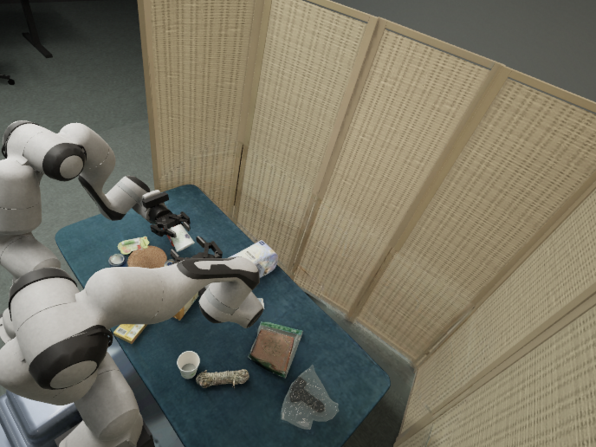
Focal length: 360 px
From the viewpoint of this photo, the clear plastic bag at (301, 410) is 1.23 m away.
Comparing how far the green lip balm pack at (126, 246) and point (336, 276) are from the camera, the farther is point (336, 276).
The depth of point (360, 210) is 1.91 m.
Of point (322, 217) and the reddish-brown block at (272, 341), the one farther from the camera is point (322, 217).
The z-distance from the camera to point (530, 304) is 1.31 m.
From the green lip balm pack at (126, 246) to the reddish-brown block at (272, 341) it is 0.77 m.
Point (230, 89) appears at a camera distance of 1.74 m.
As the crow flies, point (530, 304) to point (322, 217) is 1.08 m.
